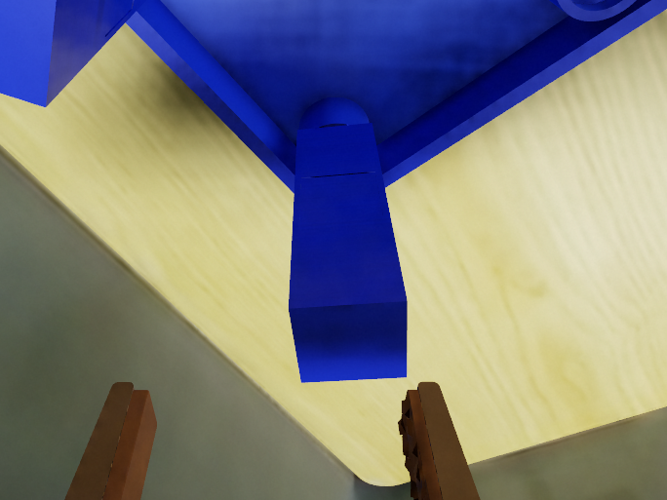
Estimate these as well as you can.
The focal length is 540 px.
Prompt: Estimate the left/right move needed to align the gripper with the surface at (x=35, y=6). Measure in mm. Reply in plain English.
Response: Roughly 41 mm left.

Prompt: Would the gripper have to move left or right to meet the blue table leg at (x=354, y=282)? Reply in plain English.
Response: That's right.

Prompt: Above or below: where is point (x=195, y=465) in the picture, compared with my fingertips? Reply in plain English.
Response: Point (x=195, y=465) appears below the fingertips in the picture.

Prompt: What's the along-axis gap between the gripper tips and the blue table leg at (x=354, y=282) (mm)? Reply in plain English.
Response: About 36 mm, forward only.

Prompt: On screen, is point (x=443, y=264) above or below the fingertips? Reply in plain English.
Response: Point (x=443, y=264) appears above the fingertips in the image.

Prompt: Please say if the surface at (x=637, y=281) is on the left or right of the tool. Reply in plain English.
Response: From what I can see, right.

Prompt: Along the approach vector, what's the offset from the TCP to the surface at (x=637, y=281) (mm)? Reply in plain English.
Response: Roughly 152 mm ahead of the tips.

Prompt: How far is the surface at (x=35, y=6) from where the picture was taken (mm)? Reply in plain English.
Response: Approximately 94 mm.

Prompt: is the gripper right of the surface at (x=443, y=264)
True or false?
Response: false

